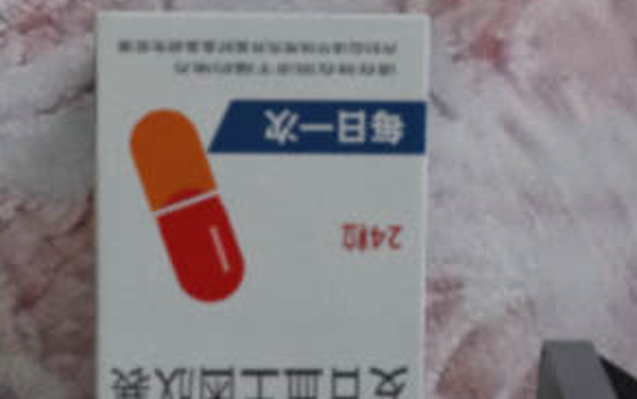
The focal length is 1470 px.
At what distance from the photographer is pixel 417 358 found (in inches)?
7.15

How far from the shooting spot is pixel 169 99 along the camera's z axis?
0.177 meters

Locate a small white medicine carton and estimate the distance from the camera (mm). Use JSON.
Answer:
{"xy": [269, 347], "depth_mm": 180}

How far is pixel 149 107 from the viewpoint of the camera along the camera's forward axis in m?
0.177

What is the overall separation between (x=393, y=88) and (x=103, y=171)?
3.6 cm

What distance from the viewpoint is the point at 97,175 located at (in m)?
0.177

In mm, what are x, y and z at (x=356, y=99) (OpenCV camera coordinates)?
(5, -12, 179)

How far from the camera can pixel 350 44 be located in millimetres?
179

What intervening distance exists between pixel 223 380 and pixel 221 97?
1.36 inches

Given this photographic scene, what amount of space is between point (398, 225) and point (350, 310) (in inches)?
0.47

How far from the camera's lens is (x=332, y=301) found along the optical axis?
0.180m

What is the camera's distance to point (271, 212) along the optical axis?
0.179 m

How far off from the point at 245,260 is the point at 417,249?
0.021 metres

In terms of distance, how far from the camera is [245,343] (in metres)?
0.180

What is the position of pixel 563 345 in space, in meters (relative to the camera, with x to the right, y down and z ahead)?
(0.030, 0.018, 0.182)
